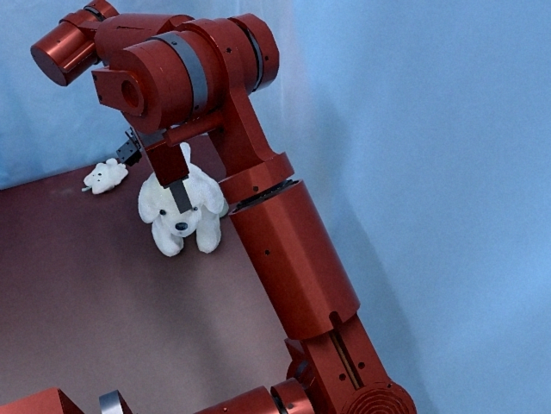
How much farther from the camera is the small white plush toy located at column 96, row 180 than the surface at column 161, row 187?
7.3 in.
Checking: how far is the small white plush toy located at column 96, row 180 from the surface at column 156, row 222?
6.4 in.
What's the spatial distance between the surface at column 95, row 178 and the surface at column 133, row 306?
9.8 in.
